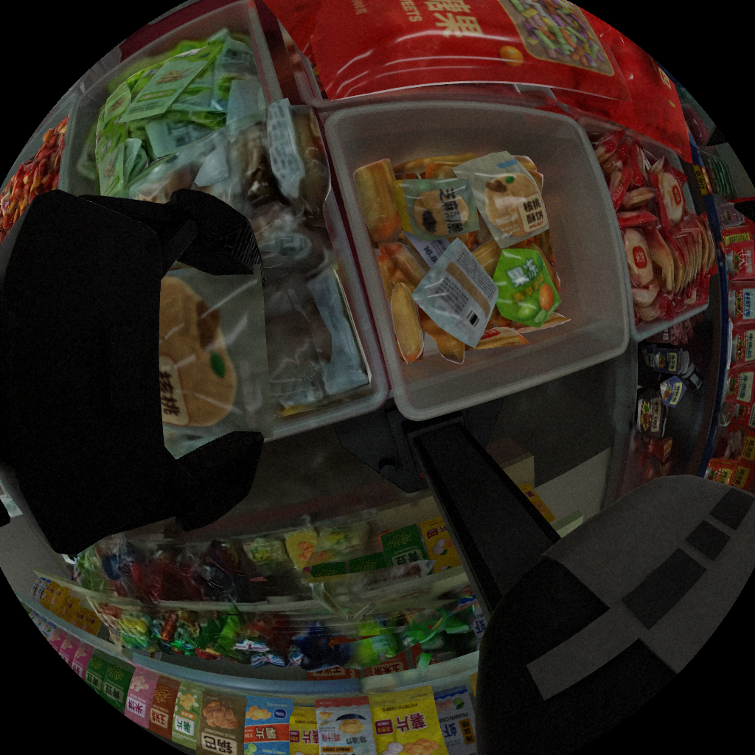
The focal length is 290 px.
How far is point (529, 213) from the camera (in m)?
0.270
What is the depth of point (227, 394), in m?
0.151
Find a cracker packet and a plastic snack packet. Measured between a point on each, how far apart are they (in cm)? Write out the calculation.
Cracker packet: pixel (661, 265), depth: about 22.8 cm
Plastic snack packet: pixel (343, 349), depth: about 22.5 cm
Offset across the image: about 41.4 cm
Depth offset = 22.8 - 22.5 = 0.3 cm
Distance = sqrt(offset across the image^2 + depth offset^2) = sqrt(41.4^2 + 0.3^2) = 41.4 cm
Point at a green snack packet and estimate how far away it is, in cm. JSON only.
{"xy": [527, 278], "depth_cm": 30.3}
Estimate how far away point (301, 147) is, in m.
0.160
